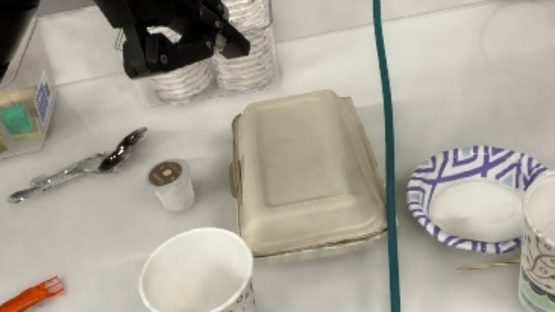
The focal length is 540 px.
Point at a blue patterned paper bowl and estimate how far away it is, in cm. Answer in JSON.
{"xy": [463, 215], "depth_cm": 56.3}
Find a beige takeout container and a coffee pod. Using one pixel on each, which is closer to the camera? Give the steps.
Beige takeout container: pixel (305, 211), depth ~ 50.0 cm
Coffee pod: pixel (176, 194), depth ~ 60.5 cm
Comparison: 50.0 < 60.5
Closer: beige takeout container
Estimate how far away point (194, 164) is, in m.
0.682
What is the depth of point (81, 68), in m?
0.850
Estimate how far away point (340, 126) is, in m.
0.573
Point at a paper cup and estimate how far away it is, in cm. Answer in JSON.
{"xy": [199, 285], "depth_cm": 47.8}
